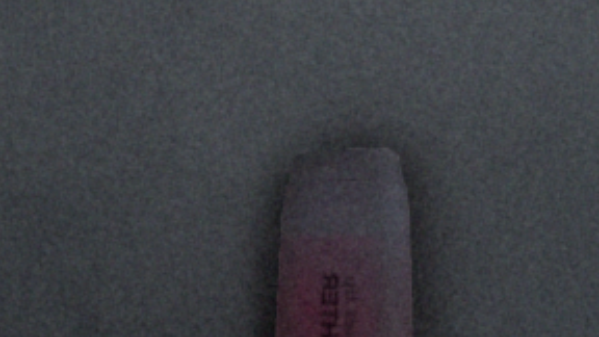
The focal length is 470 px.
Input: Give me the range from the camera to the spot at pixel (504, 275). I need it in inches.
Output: approximately 3.3 inches
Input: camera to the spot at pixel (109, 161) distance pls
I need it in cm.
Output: approximately 11.8 centimeters
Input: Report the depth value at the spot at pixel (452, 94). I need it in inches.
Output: approximately 3.7 inches
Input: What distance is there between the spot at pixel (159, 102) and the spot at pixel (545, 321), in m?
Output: approximately 0.095 meters
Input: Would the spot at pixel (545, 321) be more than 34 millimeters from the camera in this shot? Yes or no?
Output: yes
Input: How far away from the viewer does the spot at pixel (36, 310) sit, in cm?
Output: approximately 11.6 centimeters
